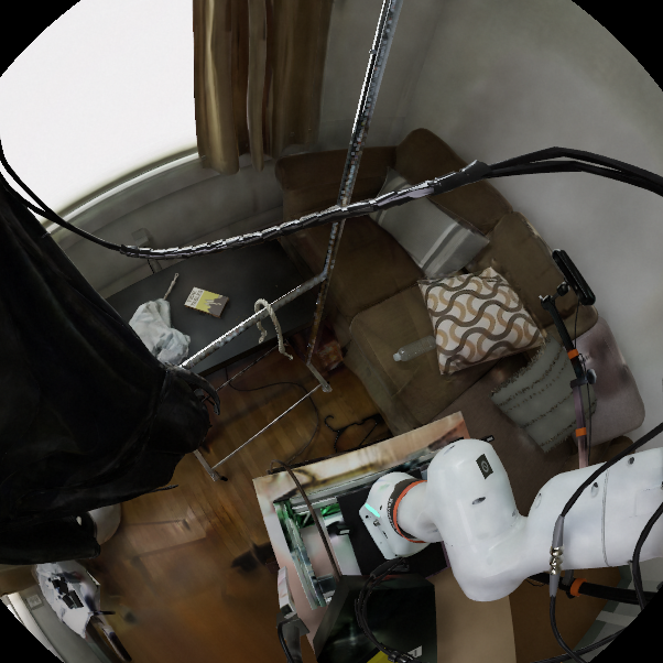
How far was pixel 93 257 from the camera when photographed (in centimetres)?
116.8

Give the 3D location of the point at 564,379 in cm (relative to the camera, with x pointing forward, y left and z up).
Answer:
(95.0, -101.1, -20.0)

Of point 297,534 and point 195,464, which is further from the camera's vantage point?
point 195,464

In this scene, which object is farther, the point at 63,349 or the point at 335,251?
the point at 335,251

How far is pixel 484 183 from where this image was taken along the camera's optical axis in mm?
1165

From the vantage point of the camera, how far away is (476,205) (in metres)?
1.198

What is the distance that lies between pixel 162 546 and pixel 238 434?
2.556 ft

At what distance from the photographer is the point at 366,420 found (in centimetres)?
145.8

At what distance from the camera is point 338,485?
635mm

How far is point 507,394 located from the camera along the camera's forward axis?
3.363 feet

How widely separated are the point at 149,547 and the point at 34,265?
60.42 inches

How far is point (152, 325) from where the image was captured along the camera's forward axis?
985 millimetres

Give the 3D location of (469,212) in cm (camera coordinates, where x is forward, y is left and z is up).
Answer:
(123.4, -68.7, 59.5)

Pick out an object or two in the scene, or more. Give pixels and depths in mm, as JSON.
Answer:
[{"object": "patterned cushion", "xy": [471, 323], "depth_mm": 1088}, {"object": "clothes rack", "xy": [350, 173], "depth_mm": 464}, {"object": "clear plastic water bottle", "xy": [425, 343], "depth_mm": 1116}, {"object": "book", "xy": [204, 299], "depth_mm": 1104}]

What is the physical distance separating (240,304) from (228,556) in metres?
1.233

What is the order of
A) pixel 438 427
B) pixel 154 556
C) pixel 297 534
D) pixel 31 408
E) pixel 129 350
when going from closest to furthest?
pixel 31 408
pixel 129 350
pixel 297 534
pixel 438 427
pixel 154 556

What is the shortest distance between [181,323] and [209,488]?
823 mm

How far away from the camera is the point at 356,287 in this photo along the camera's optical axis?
1.241m
